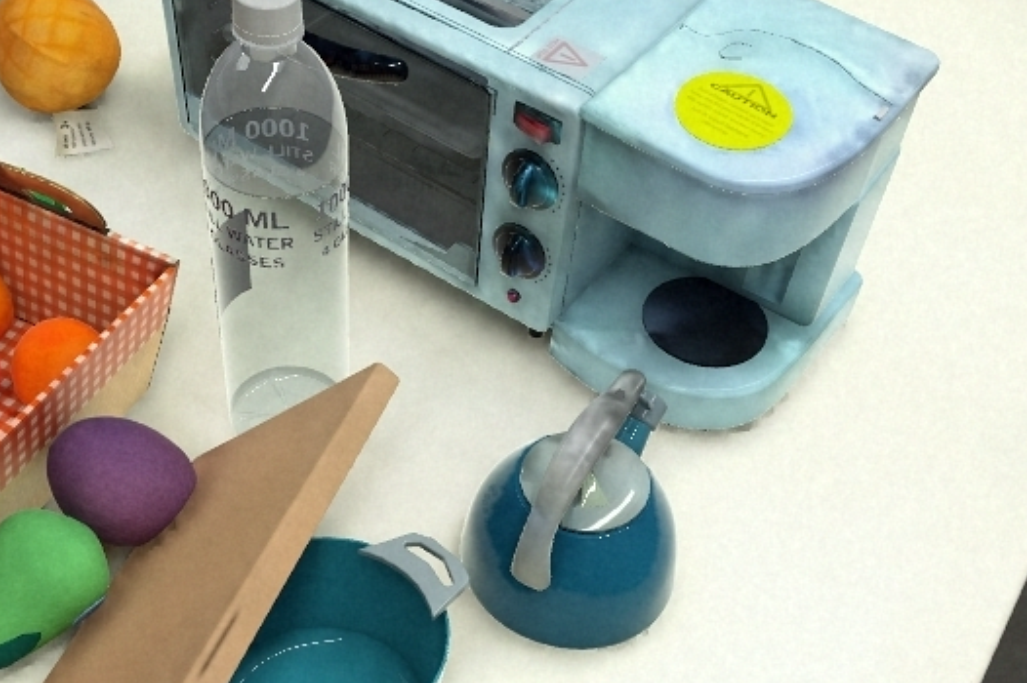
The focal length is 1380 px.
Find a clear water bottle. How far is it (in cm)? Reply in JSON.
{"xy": [262, 229], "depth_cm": 68.3}
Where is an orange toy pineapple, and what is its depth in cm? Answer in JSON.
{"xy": [32, 20], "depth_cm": 95.1}
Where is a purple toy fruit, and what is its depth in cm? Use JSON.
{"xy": [116, 502], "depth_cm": 72.2}
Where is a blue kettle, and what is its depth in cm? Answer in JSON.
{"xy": [633, 584], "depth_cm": 73.9}
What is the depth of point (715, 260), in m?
0.755
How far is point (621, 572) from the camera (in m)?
0.733
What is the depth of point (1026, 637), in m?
1.736
